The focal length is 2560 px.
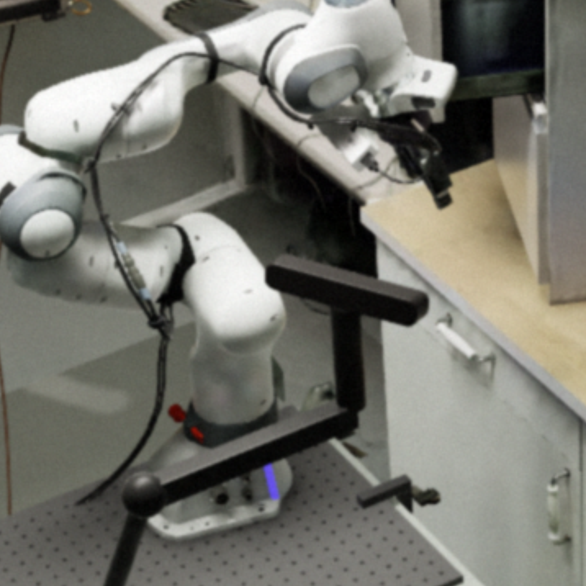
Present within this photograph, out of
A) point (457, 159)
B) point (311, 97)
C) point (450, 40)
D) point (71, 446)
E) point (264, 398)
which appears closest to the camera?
point (311, 97)

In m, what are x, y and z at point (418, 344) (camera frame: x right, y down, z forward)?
(0.206, 0.085, 4.223)

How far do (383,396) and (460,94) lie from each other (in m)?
1.607

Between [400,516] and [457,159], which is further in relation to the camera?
[457,159]

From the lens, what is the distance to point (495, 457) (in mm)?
4098

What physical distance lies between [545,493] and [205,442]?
2.424ft

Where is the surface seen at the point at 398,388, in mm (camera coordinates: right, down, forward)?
(179, 163, 4355)

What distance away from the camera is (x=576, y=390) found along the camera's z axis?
374.6cm

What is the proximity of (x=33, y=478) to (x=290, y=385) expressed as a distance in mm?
579

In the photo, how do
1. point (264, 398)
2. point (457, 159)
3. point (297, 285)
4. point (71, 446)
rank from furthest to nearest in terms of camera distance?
point (71, 446) → point (457, 159) → point (264, 398) → point (297, 285)

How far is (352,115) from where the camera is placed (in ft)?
10.870

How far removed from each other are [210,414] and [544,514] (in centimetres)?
77.9

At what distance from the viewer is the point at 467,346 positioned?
3993 mm

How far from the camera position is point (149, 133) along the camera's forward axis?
123.74 inches

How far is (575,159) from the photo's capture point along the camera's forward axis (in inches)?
149.09

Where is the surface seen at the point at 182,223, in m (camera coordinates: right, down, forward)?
(-0.146, -0.092, 3.379)

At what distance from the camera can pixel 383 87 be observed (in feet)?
10.684

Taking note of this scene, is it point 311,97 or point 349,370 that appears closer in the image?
point 349,370

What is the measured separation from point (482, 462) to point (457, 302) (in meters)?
0.311

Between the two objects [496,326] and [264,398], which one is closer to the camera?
[264,398]

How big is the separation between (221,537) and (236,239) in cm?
41.2

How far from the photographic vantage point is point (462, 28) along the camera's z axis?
12.069ft

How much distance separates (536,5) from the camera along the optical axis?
3672 millimetres
